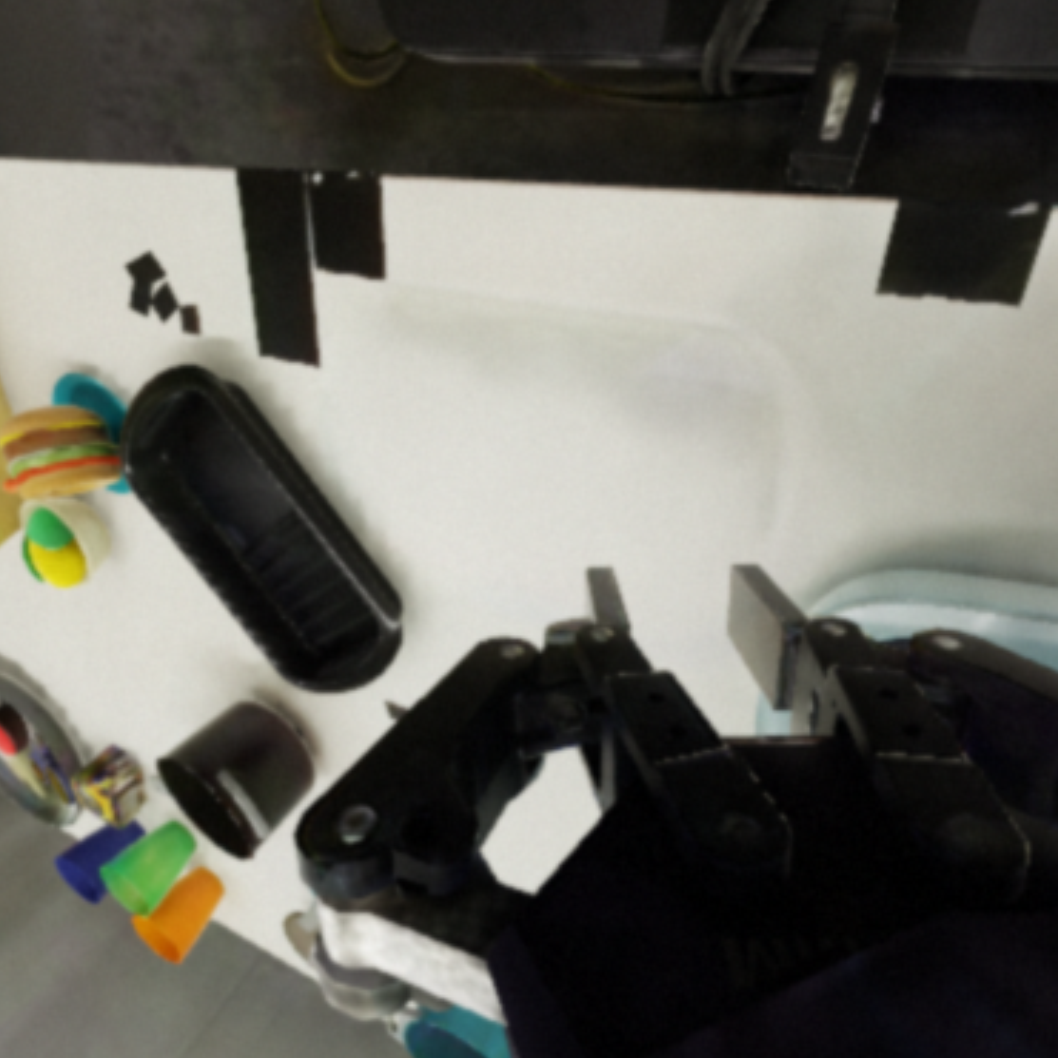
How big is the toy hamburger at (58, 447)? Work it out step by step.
Real span ≈ 7.2 cm
Opposite edges: (53, 405), (64, 496)
Span in pixels = √((64 − 53)² + (496 − 405)²) = 92 px
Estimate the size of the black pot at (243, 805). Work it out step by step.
Real span ≈ 10.7 cm
Opposite edges: (195, 730), (287, 818)
Span in pixels = √((287 − 195)² + (818 − 730)²) = 127 px
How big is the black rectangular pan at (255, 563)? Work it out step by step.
Real span ≈ 25.3 cm
Opposite edges: (145, 384), (370, 681)
Span in pixels = √((370 − 145)² + (681 − 384)²) = 373 px
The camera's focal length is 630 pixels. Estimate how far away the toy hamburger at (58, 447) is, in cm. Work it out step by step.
Depth = focal length × real span / span in pixels = 630 × 7.2 / 92 = 49.3 cm
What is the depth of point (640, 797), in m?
0.09
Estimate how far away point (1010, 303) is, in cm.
24.4
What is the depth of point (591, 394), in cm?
33.0
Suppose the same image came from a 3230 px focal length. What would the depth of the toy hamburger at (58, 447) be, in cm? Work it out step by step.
Depth = focal length × real span / span in pixels = 3230 × 7.2 / 92 = 252.8 cm
